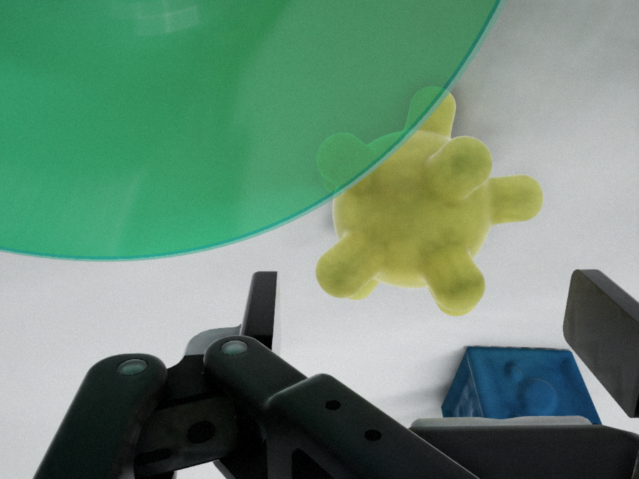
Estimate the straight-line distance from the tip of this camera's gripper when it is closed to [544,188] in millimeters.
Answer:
82

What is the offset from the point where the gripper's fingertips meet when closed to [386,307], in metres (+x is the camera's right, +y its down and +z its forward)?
(0.002, 0.018, 0.093)

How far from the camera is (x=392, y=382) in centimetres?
30.4

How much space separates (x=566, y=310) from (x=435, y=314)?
108 mm

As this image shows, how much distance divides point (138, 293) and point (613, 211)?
198 mm

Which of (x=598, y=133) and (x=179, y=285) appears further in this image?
(x=179, y=285)

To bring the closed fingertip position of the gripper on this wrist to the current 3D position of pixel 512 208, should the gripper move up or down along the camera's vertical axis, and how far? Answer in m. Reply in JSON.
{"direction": "up", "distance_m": 0.022}

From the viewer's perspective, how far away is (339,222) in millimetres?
178

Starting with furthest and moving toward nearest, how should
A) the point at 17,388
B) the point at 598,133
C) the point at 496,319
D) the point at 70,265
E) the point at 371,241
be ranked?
the point at 17,388, the point at 496,319, the point at 70,265, the point at 598,133, the point at 371,241

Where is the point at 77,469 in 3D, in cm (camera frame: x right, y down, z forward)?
(-3.4, 3.3, 8.3)

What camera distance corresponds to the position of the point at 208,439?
0.112 metres

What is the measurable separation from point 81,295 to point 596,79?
8.53 inches

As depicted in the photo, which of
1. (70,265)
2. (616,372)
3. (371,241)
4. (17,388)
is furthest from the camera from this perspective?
(17,388)

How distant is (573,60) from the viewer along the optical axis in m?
0.187

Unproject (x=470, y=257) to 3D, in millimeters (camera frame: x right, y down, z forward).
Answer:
(42, 5, 165)

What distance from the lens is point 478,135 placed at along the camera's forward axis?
205 millimetres

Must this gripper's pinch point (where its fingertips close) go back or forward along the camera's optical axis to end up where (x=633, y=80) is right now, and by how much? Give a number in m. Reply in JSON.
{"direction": "forward", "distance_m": 0.021}

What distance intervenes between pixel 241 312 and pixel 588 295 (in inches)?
6.11

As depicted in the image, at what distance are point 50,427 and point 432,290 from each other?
256 mm

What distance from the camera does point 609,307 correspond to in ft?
0.460

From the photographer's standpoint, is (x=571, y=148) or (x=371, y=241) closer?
(x=371, y=241)

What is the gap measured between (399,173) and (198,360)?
0.257 feet

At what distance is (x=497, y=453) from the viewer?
9.0 cm

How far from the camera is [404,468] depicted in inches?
3.05

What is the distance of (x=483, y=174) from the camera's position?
0.494ft

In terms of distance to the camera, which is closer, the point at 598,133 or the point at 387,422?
the point at 387,422

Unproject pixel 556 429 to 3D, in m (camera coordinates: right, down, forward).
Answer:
(0.038, 0.031, 0.095)
